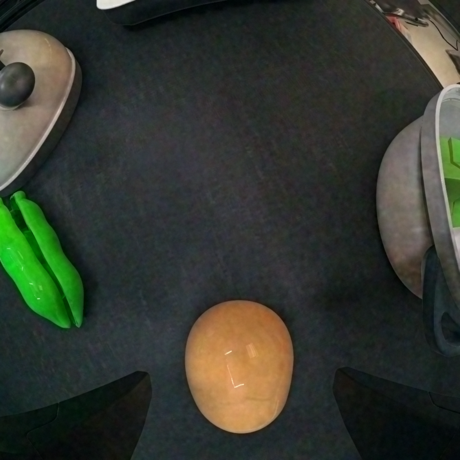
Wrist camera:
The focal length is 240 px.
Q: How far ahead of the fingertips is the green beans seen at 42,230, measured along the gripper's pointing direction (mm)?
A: About 22 millimetres
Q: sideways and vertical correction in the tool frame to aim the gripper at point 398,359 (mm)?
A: Right by 97 millimetres, down by 24 millimetres
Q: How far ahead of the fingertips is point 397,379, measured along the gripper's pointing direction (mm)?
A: About 36 millimetres
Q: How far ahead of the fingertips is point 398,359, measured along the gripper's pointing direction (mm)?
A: About 37 millimetres
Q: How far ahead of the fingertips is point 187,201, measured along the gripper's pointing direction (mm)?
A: About 41 millimetres
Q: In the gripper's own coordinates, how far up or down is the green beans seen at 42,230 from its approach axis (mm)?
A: Up by 54 millimetres
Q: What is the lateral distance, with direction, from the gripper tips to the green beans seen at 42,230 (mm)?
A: Left by 96 millimetres
